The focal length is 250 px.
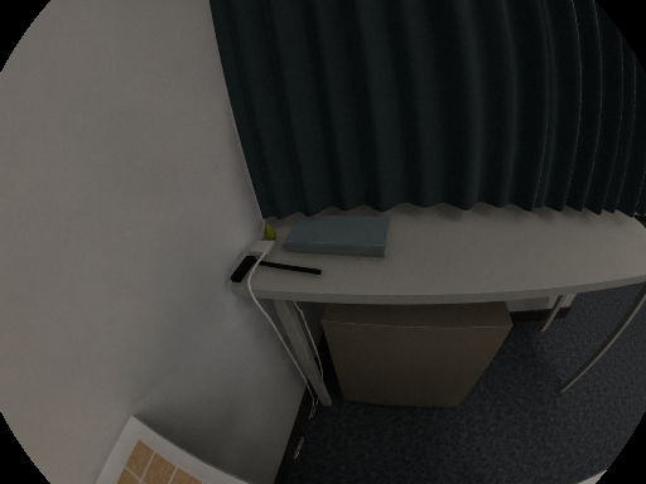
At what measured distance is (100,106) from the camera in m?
0.189

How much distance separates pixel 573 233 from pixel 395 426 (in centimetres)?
85.6

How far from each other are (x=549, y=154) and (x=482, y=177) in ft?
0.591

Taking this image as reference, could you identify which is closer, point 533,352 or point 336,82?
point 336,82

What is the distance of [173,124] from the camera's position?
31.7 centimetres

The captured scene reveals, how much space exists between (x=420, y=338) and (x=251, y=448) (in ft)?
1.702

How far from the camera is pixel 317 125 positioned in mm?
488

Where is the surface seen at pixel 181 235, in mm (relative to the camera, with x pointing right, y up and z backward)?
(-224, 11, -353)

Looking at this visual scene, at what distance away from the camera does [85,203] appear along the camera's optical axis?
193 mm

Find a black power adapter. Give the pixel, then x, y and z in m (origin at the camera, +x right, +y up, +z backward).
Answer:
(242,271), at (-0.157, -0.058, -0.475)

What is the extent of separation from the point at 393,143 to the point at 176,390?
1.983 ft

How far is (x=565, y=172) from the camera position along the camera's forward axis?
361 mm

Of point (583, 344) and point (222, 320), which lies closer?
point (222, 320)

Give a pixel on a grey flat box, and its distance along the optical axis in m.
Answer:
(377,237), 0.462 m

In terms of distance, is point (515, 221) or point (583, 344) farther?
point (583, 344)

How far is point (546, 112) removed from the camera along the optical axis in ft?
1.013

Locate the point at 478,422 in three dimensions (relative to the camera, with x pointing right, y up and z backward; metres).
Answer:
(0.590, -0.685, -0.646)

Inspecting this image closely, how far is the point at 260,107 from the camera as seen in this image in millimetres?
447

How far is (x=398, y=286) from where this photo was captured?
392 mm
